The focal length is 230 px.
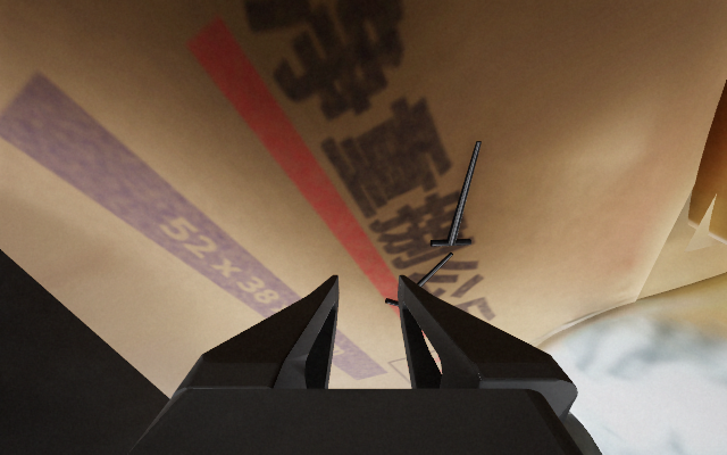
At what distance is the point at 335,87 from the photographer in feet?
0.35

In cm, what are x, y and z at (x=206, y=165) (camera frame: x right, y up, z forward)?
(-8.9, 3.5, 12.7)

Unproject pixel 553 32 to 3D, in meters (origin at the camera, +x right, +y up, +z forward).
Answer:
(0.081, 0.083, 0.096)

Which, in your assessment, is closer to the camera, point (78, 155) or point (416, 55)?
point (416, 55)

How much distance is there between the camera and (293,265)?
0.18 metres

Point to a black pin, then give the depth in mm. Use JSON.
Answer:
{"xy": [464, 191], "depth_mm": 136}

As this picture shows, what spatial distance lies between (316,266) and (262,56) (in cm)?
13.2

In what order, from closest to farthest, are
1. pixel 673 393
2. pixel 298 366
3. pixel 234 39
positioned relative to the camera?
pixel 298 366 → pixel 234 39 → pixel 673 393

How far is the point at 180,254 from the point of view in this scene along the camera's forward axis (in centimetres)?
16.6

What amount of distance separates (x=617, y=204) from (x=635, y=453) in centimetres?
22.7

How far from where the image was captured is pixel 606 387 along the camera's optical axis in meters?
0.20

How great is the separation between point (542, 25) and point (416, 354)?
5.81 inches

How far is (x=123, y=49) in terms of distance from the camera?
9.6cm

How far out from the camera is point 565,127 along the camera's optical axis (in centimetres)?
11.9

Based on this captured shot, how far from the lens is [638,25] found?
95 millimetres

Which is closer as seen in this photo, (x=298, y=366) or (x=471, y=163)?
(x=298, y=366)

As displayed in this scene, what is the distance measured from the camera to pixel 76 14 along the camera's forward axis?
89 mm

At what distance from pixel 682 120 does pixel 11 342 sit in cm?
38.4
